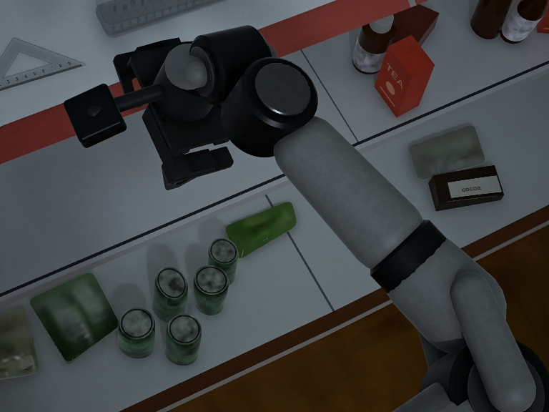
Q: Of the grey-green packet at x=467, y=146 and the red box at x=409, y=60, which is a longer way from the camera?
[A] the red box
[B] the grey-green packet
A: B
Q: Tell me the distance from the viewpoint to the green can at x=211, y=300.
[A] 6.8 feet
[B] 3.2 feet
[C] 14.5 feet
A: A
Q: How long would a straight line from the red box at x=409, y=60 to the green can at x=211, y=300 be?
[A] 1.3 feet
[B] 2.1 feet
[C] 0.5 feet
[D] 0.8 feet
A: B
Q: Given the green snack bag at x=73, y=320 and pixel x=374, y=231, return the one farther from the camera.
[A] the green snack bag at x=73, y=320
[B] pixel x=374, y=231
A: A
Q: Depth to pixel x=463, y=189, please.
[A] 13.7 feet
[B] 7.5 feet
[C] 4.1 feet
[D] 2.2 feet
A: B
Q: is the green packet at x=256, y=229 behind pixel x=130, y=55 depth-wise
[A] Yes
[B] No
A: A
